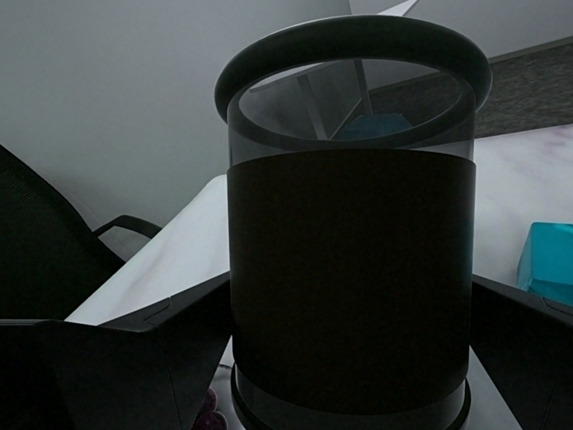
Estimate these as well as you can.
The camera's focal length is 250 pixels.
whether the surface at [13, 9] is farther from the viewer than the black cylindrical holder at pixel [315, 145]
Yes

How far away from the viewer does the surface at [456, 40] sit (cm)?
5.2 cm

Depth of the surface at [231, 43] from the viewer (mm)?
1428 mm

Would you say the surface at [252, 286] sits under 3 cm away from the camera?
No

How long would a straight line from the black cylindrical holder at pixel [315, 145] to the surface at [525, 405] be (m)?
0.087 m

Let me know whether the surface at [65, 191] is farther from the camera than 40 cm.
Yes

